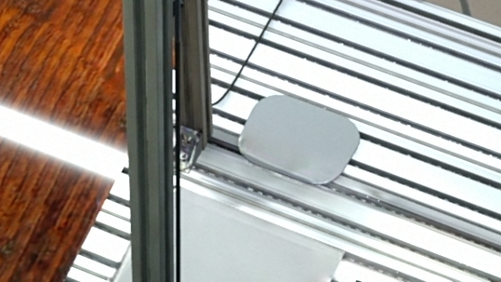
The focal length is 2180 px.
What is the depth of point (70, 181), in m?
2.497
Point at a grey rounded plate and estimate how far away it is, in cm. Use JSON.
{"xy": [287, 136], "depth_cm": 254.0}
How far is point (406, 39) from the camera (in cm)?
265.4
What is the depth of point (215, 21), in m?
2.655
